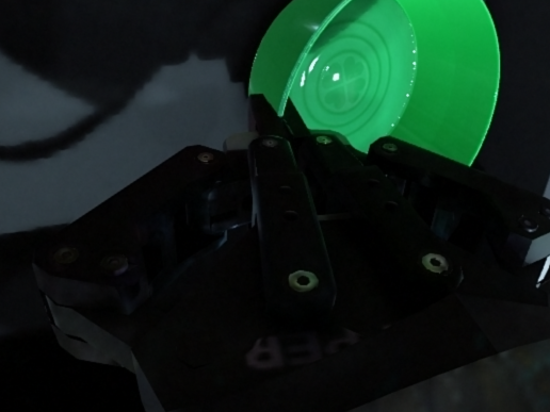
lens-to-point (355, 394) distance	5 cm
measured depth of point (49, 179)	18 cm
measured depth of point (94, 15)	16 cm
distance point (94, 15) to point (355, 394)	16 cm
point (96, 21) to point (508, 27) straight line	21 cm
